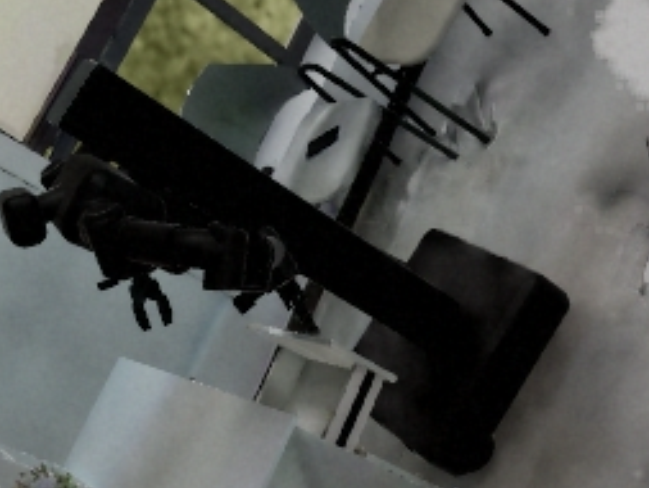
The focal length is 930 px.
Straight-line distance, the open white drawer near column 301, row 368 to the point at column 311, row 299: 1.15 metres.
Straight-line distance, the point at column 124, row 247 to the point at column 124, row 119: 0.34 metres.
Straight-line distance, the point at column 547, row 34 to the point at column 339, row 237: 1.47 metres.
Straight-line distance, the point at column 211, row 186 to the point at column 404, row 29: 1.33 metres.
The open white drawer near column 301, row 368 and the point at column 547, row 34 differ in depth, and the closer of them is the open white drawer near column 301, row 368.
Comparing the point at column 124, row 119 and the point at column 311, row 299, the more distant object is the point at column 311, row 299.
